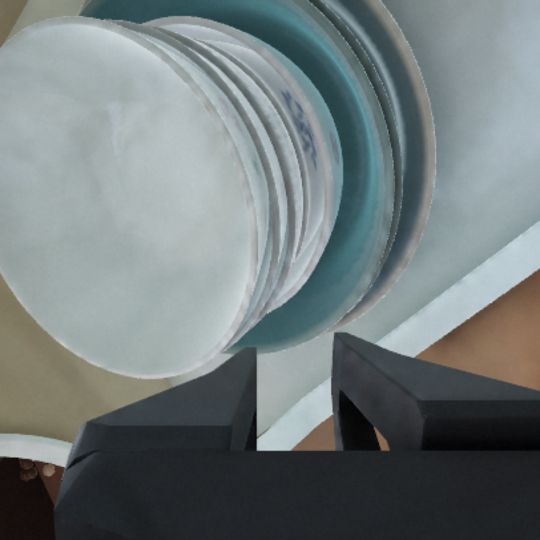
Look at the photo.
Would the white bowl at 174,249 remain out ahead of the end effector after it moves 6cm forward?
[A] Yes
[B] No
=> [A] Yes
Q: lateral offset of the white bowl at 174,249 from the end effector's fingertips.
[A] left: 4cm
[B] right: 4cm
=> [A] left: 4cm
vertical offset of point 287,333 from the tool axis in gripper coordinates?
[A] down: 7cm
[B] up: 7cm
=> [A] down: 7cm
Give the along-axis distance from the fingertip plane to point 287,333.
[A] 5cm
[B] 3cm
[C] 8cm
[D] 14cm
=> [D] 14cm
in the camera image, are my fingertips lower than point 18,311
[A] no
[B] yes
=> [B] yes
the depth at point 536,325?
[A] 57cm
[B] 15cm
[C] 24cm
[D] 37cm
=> [D] 37cm
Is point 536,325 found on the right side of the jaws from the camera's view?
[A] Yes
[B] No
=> [A] Yes
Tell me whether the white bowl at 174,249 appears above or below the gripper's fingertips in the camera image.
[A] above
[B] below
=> [A] above
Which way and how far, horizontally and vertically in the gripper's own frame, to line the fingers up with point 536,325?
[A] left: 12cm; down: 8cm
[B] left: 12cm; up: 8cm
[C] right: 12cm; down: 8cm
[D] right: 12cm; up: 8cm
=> [C] right: 12cm; down: 8cm
